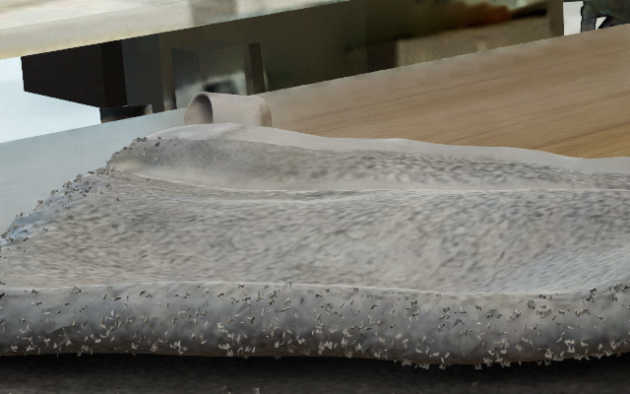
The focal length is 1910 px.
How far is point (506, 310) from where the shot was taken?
0.341m

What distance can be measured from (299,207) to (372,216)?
22 millimetres

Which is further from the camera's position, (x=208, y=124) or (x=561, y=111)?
(x=561, y=111)

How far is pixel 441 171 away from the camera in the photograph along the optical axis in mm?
482

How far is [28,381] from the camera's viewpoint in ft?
1.233

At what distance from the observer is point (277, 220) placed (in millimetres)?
437

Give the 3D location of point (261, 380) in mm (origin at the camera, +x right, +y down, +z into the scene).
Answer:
(-10, 36, 370)

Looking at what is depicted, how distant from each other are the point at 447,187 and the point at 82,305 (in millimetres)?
138

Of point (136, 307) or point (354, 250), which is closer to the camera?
point (136, 307)

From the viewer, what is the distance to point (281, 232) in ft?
1.413

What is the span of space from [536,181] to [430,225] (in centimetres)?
5.7

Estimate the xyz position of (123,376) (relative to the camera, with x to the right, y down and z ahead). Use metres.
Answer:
(-0.038, 0.036, 0.377)

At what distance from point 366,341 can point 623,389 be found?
4.8 cm

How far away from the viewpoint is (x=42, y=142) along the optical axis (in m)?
0.655

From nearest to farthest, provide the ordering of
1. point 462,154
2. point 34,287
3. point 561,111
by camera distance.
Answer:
1. point 34,287
2. point 462,154
3. point 561,111

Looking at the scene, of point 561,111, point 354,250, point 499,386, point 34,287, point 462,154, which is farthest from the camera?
point 561,111

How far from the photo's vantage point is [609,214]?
40.3 centimetres

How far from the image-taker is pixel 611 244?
389 mm

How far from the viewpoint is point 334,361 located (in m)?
0.378

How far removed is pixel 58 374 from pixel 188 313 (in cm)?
3.8

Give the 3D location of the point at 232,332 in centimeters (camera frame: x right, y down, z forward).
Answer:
(-1.5, 2.5, 35.3)

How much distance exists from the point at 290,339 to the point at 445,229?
0.257ft
